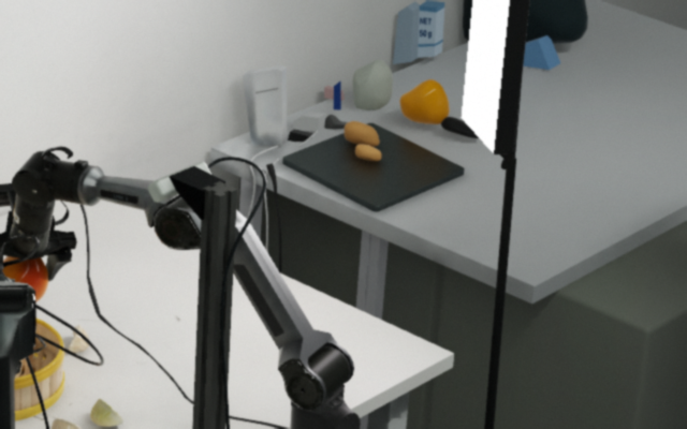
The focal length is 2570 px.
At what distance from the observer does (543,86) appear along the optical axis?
4.921m

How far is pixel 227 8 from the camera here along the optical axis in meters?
4.499

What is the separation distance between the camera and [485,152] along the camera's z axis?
4.627m

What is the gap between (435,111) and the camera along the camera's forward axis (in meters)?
4.648

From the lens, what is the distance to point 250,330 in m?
3.922

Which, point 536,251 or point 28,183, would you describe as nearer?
point 28,183

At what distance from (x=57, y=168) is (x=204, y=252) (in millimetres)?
542

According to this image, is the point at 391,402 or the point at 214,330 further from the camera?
the point at 391,402

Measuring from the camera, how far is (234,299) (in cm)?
400.9

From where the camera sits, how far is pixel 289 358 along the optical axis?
11.531 ft

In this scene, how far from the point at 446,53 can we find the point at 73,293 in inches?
50.94

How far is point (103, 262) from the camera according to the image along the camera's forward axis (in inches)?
161.14

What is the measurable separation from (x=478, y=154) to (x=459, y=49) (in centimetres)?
49.3

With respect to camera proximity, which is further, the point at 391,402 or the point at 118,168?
the point at 118,168

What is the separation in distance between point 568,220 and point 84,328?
3.092ft

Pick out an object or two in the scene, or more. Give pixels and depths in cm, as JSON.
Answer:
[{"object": "yellow green dumpling", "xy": [104, 417], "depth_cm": 363.2}, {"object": "black rectangular slab", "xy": [330, 157], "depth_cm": 453.5}]

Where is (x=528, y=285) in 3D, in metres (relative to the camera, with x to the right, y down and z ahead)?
(0.301, 0.116, 4.177)

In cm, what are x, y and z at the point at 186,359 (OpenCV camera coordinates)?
(-23.4, 21.7, 382.8)
